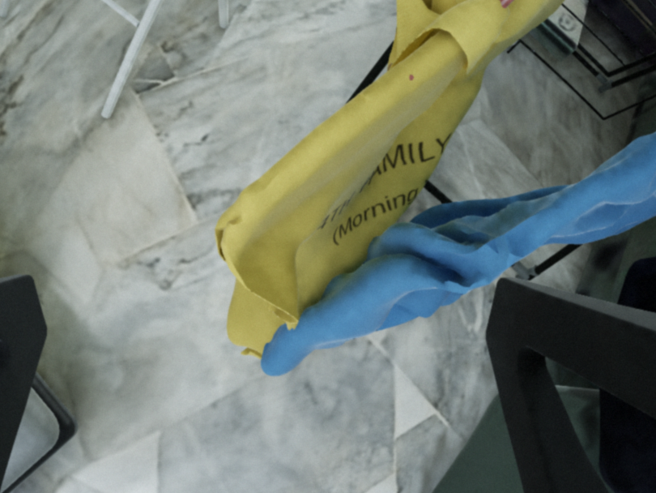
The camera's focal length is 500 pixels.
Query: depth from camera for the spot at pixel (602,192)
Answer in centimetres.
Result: Depth: 26.2 centimetres.
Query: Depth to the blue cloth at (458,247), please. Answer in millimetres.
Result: It's 304 millimetres away.
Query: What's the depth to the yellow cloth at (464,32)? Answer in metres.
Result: Roughly 0.266 metres.
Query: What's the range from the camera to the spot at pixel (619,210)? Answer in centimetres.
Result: Close to 32.2 centimetres.
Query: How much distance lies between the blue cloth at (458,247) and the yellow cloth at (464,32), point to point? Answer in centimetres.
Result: I get 13.1 centimetres.
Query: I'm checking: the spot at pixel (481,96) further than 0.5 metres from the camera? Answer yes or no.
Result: yes
